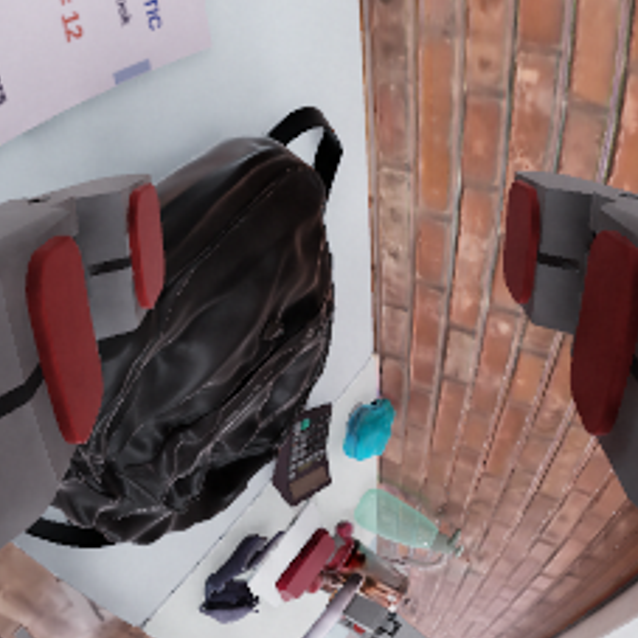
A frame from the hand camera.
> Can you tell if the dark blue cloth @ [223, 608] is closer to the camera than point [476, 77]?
No
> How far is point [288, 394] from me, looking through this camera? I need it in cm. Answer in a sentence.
The depth is 49.7cm.
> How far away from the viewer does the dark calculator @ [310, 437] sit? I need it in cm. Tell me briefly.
Roughly 75.0cm from the viewpoint.
